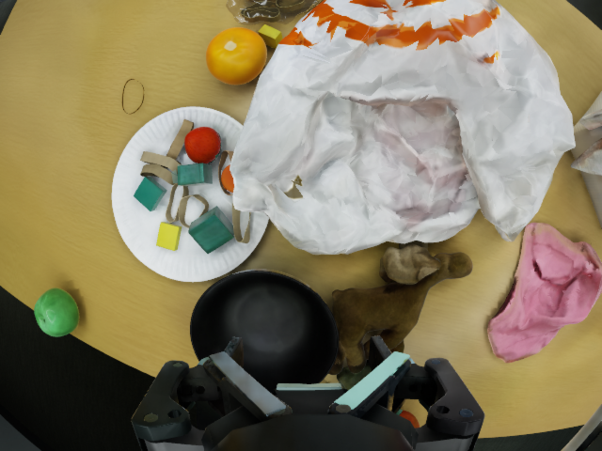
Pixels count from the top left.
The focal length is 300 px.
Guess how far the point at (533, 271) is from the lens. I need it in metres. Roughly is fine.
Estimated at 0.36 m.
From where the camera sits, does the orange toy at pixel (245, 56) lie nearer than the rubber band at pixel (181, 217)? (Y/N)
Y.
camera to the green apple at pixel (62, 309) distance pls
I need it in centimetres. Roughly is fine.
The green apple at pixel (62, 309) sits about 34 cm away.
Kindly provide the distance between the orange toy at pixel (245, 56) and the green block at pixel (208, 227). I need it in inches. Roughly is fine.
About 8 in.
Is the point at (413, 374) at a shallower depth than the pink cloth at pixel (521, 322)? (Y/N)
Y.
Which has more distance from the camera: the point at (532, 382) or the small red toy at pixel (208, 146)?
The point at (532, 382) is farther.
